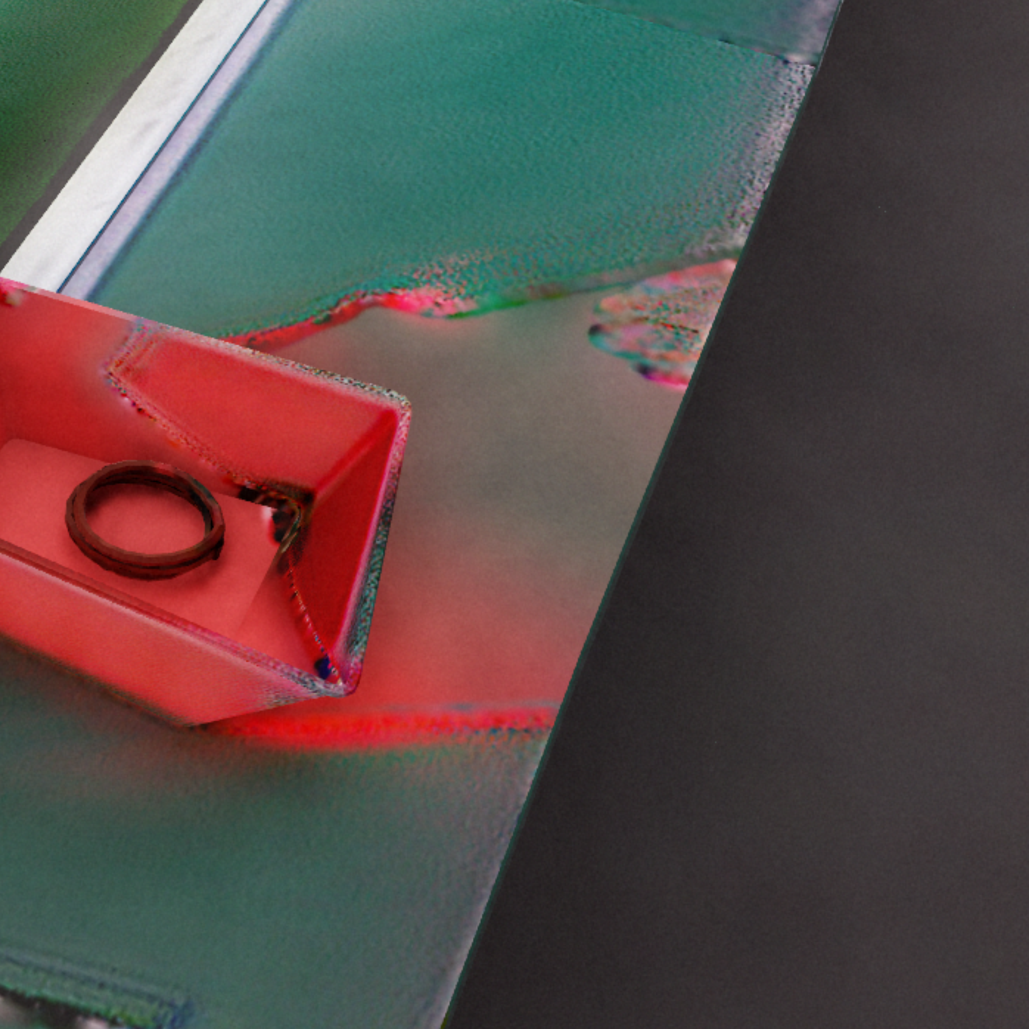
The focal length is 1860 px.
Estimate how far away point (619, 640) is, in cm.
180.8
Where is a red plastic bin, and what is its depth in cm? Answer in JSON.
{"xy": [139, 535], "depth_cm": 96.0}
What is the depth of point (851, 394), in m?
2.034
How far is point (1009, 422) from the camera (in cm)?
201.3
